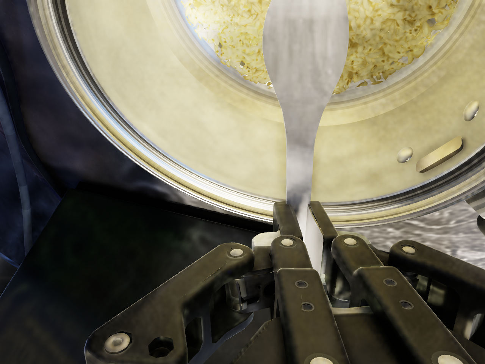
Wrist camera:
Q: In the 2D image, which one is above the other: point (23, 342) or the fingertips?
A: The fingertips appear above point (23, 342) in the 2D image.
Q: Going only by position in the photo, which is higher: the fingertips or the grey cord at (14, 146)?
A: In the photo, the grey cord at (14, 146) appears higher than the fingertips.
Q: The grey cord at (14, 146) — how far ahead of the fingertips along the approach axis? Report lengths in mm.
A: That'd be 201 millimetres.
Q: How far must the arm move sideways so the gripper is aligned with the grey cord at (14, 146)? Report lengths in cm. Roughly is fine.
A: I'd say 25 centimetres left.
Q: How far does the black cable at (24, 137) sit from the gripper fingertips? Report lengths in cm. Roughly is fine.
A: I'd put it at 35 centimetres.
